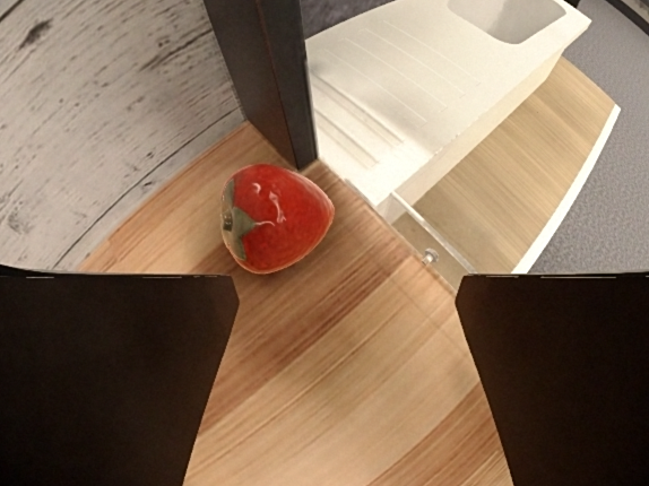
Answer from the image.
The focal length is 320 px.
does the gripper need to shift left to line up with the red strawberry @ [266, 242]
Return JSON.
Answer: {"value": true}
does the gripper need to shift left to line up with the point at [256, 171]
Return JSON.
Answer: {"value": true}
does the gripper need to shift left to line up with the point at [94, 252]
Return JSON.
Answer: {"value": true}
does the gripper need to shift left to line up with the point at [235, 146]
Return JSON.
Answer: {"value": true}
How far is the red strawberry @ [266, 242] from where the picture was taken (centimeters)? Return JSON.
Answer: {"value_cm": 10.0}
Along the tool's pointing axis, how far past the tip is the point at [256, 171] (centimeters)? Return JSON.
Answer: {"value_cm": 3.4}
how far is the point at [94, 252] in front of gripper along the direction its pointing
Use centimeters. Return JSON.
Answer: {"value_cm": 4.1}
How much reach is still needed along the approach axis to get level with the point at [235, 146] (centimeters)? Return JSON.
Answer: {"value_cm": 9.0}
